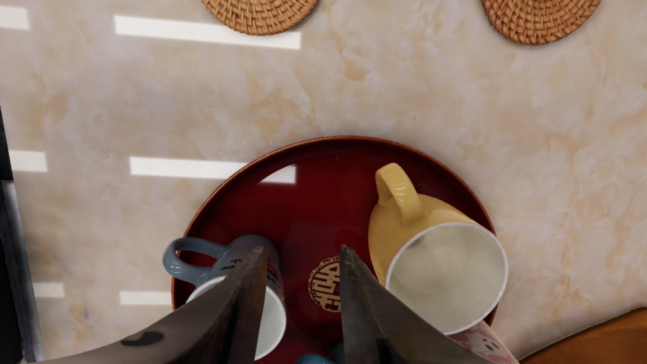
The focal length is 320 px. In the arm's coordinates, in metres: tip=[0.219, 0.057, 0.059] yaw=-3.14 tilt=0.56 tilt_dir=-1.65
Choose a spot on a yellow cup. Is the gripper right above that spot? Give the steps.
Yellow cup: pixel (447, 260)
Where the gripper would land: (300, 163)
Gap right in the picture: about 0.123 m
Gap up in the picture: about -0.067 m
Picture right, in the arm's axes = (cos(yaw), sin(yaw)) = (cos(-3.14), sin(-3.14)) = (-1.000, -0.002)
Picture up, in the arm's axes = (-sin(yaw), cos(yaw)) = (0.002, -1.000)
Move = gap right * picture right + gap up * picture up = 0.123 * (-1.000, -0.002) + (-0.067) * (0.002, -1.000) = (-0.123, 0.067) m
Goal = tip + move = (0.219, 0.057) + (-0.123, 0.067) = (0.096, 0.124) m
Length of the move = sqrt((-0.123)^2 + 0.067^2) = 0.140 m
Lined up (within 0.02 m)? 0.140 >= 0.02, so no
